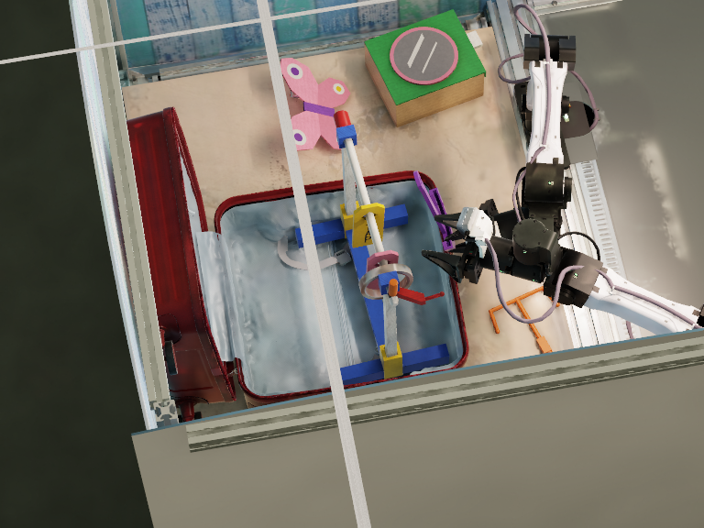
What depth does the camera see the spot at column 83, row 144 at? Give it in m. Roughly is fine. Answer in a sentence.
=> It's roughly 5.8m from the lens.
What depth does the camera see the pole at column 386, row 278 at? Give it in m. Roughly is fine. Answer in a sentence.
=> It's roughly 4.3m from the lens.
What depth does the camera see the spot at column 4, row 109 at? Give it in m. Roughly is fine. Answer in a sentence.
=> It's roughly 5.8m from the lens.
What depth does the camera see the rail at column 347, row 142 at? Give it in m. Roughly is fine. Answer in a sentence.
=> It's roughly 4.5m from the lens.
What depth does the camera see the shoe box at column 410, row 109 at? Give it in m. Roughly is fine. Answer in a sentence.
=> It's roughly 4.9m from the lens.
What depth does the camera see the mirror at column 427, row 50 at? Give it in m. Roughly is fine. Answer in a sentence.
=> It's roughly 4.9m from the lens.
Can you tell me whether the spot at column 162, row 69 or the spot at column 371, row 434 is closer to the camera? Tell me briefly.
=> The spot at column 371, row 434, I think.
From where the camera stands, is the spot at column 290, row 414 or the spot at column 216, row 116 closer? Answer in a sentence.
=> That's the spot at column 290, row 414.
